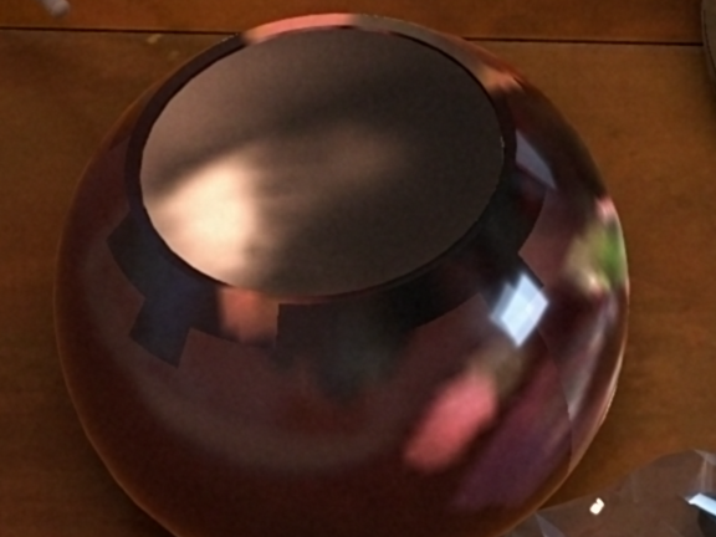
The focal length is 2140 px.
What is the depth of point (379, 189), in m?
0.253
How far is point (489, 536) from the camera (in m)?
0.263
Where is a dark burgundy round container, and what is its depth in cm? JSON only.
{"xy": [379, 205], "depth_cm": 25.1}
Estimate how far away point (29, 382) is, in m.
0.303
